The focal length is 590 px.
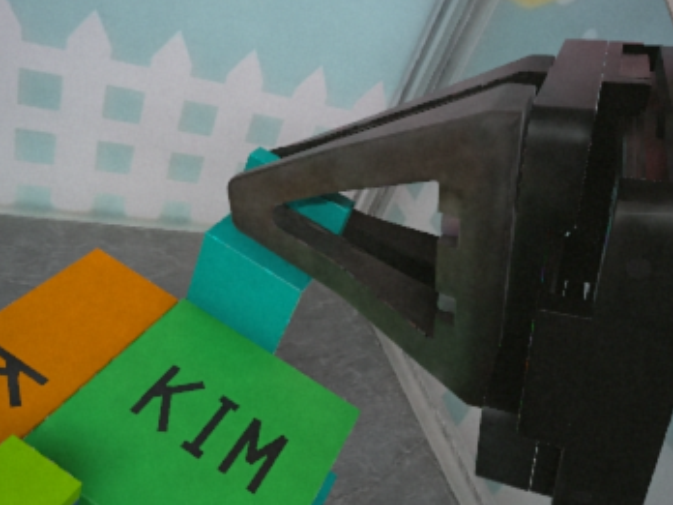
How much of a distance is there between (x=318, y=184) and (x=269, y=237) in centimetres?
2.3

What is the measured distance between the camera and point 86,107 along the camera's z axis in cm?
46.7

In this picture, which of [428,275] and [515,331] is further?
[428,275]

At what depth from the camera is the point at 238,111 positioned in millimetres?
510

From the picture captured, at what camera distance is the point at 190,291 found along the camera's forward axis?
16.9 centimetres

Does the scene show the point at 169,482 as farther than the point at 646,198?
Yes

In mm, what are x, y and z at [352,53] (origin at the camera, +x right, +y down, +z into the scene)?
(14, -170, 508)

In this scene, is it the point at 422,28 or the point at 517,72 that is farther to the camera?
the point at 422,28

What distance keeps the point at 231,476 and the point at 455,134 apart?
9.0 centimetres

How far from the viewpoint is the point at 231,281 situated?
160mm

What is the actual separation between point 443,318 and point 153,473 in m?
0.07

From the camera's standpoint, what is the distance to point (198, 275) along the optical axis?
16.4cm

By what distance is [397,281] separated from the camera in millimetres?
146

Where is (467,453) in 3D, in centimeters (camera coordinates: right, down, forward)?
(10.3, 15.8, 46.9)

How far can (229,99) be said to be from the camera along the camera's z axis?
1.643ft

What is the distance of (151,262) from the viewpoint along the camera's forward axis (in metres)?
0.47

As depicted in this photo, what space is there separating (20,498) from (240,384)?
6.2cm
